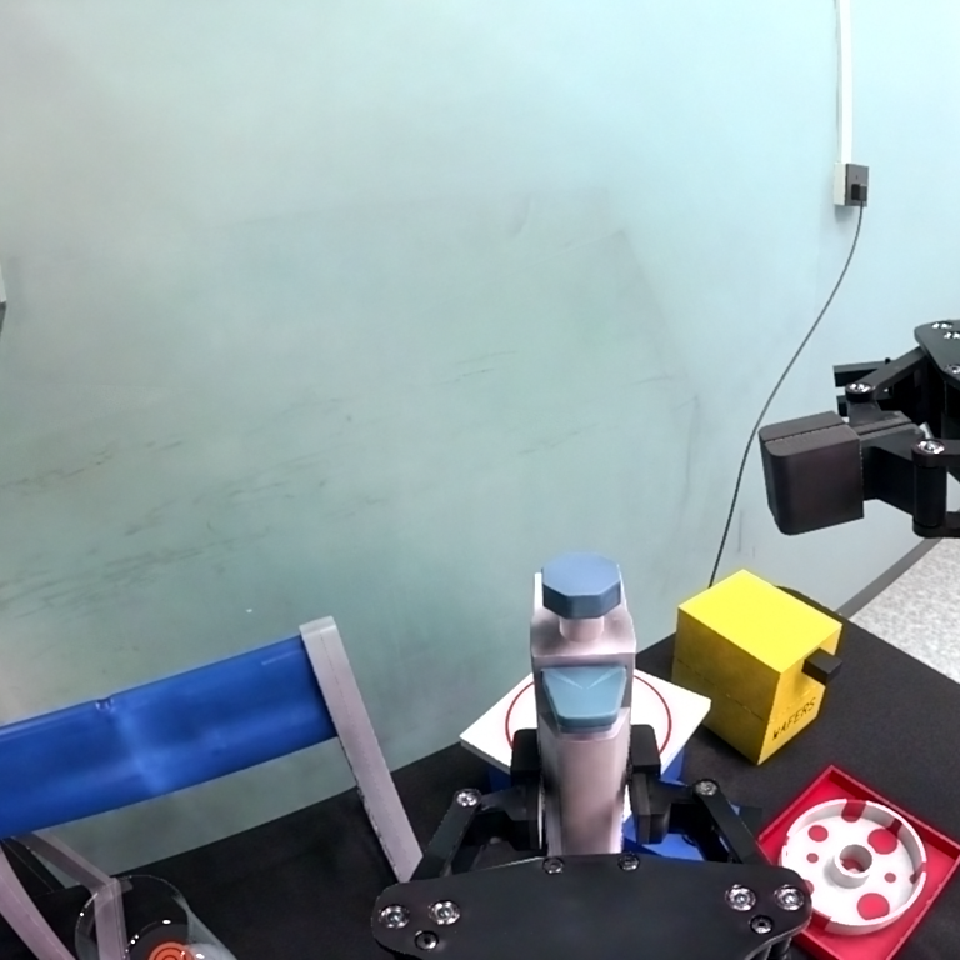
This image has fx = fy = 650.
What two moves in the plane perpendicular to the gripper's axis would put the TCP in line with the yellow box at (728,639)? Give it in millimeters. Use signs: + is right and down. 148, 166
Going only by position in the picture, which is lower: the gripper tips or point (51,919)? point (51,919)
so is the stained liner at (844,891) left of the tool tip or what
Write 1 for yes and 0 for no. 0
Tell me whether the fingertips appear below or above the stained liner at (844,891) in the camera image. above
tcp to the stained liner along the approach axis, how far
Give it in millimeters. 156
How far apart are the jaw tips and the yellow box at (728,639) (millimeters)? 408
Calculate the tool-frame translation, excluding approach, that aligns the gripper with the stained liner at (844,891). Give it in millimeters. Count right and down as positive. 229, 311
